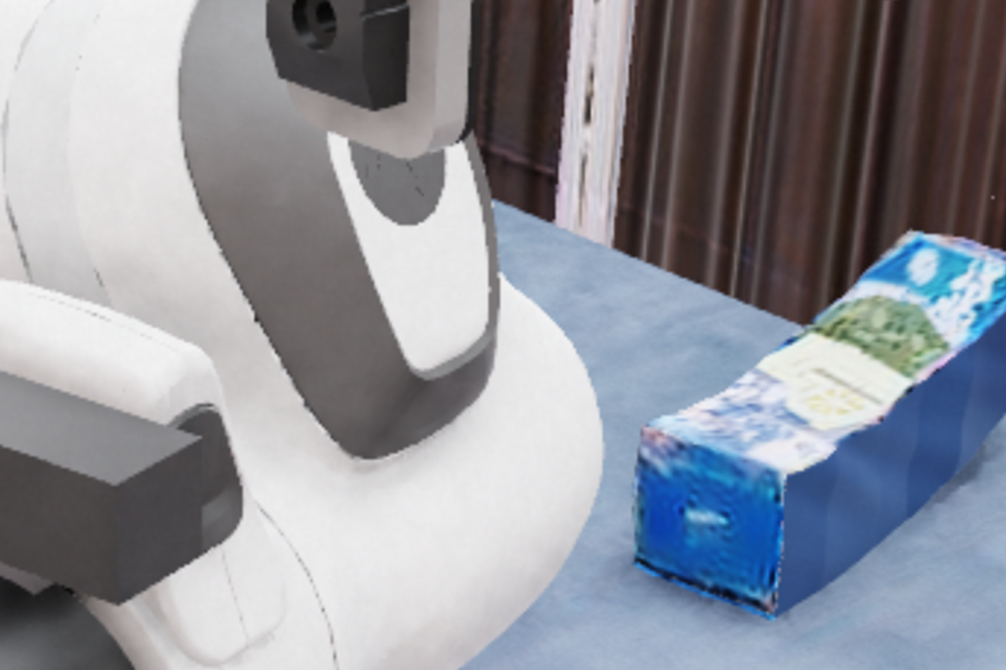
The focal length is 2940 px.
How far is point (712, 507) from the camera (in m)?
0.879
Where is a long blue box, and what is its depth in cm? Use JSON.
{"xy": [837, 437], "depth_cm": 89.1}
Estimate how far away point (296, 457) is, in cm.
62.5
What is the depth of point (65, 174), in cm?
61.2
